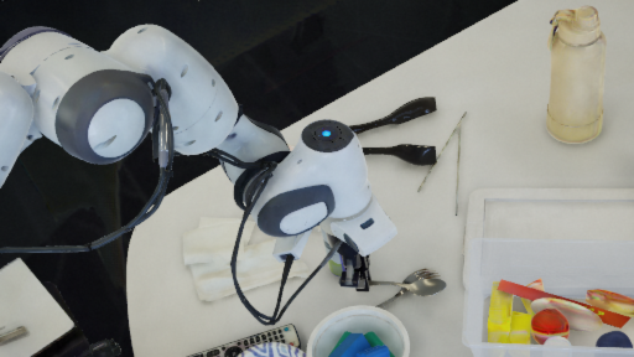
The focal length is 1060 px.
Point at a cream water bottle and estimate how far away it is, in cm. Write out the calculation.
Pixel: (576, 122)
Endpoints: (549, 85), (604, 88)
Span in pixels = sqrt((604 - 549)**2 + (88 - 85)**2) = 55 px
Real span ~ 9.2 cm
Distance = focal length * real span / span in pixels = 1060 * 9.2 / 55 = 177.3 cm
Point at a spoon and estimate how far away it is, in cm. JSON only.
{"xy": [426, 286], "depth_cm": 167.7}
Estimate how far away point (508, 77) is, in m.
2.041
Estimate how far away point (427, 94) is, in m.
2.040
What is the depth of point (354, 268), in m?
1.607
